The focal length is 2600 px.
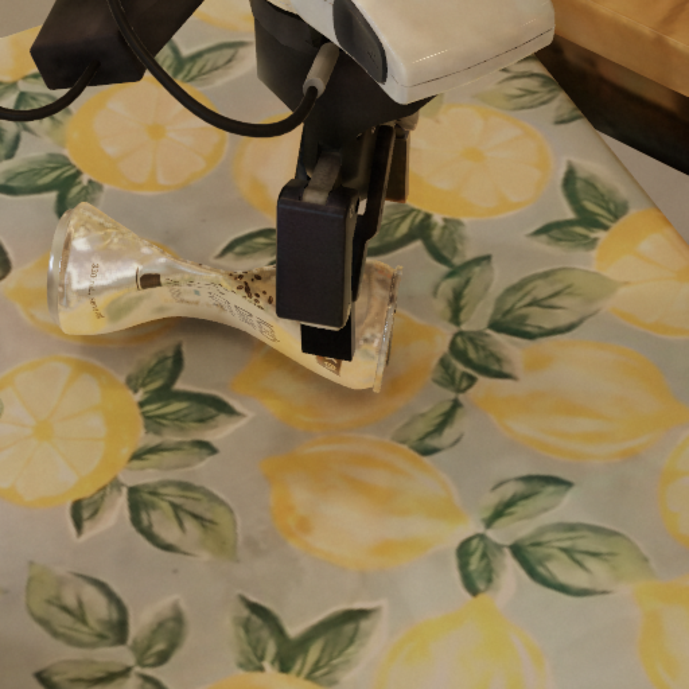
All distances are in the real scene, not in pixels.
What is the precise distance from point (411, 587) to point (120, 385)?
0.539 feet

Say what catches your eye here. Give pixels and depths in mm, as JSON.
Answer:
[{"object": "crushed can", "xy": [121, 265], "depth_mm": 1066}]

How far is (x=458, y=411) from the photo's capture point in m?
1.102

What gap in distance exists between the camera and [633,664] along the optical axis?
1.014 m

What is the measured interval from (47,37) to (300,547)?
0.249 metres

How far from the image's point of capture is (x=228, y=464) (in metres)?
1.084

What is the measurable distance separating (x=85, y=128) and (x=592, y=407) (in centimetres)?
28.8

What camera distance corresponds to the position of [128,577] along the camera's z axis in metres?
1.046

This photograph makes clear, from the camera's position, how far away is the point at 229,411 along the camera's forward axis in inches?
43.46

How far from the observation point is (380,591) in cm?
103.9

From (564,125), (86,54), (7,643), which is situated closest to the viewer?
(86,54)

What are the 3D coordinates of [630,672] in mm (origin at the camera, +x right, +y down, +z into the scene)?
(111, 128, 1012)

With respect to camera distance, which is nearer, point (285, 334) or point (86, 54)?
point (86, 54)

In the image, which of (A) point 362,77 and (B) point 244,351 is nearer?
(A) point 362,77

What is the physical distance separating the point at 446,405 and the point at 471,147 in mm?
159

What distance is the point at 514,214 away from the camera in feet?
3.871

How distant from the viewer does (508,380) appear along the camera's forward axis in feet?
3.653

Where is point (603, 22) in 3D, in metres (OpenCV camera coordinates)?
(0.122, -0.152, 1.221)
